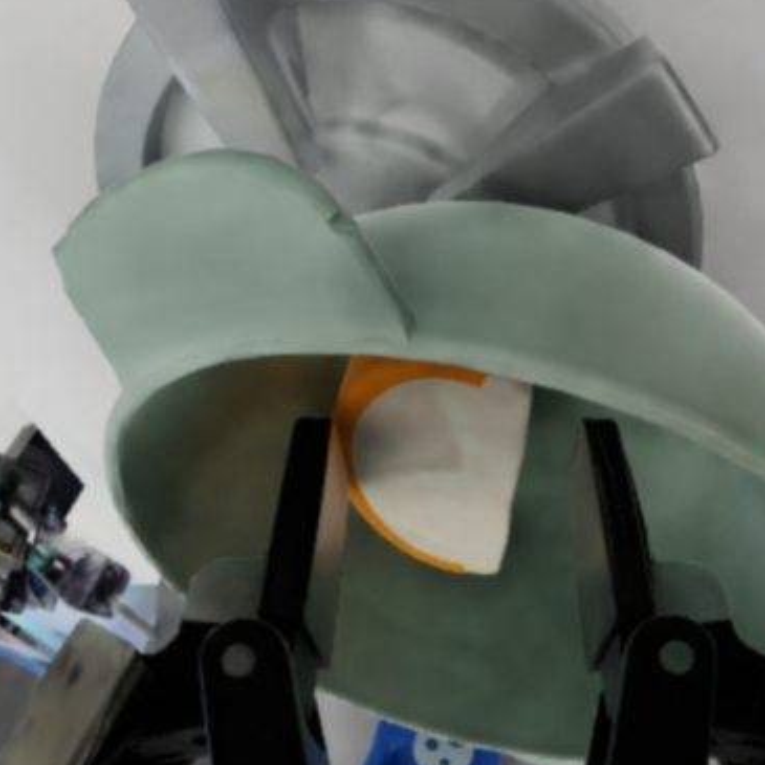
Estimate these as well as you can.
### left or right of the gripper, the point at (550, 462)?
right

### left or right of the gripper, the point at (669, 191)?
right

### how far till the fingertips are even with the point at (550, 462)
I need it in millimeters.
10 mm

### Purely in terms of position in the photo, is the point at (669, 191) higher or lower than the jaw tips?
higher

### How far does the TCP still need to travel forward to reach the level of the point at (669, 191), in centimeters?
2.4 cm

